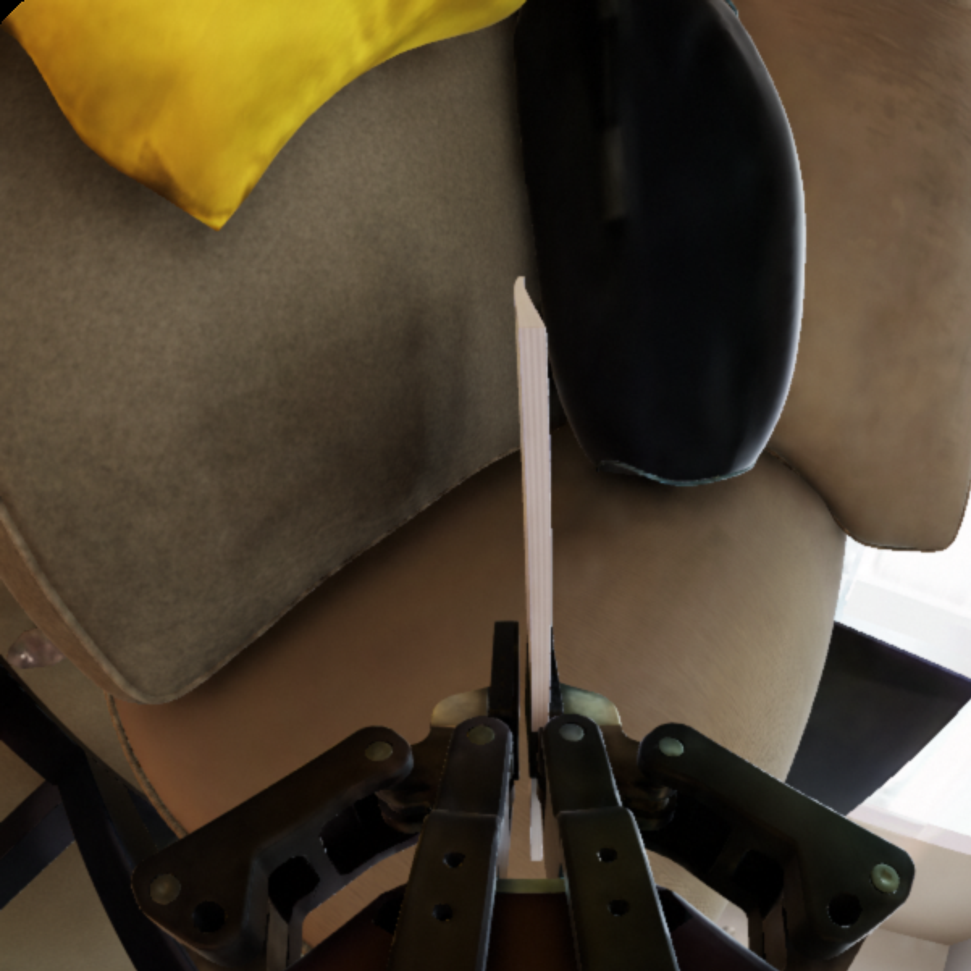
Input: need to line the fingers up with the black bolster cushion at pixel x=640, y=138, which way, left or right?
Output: Right.
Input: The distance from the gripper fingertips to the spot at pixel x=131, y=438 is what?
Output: ~17.3 cm.
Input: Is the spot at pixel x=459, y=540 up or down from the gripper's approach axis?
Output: Down.
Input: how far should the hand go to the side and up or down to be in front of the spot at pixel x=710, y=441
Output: Right 14.0 cm, then up 1.2 cm.
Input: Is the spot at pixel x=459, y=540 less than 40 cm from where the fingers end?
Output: Yep.
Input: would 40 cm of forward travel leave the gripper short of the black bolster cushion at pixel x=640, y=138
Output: Nope.
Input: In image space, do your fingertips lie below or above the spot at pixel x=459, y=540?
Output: Below.
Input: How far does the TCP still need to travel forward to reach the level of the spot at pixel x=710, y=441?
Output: ~22.7 cm.
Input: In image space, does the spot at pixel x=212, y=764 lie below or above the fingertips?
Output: Below.
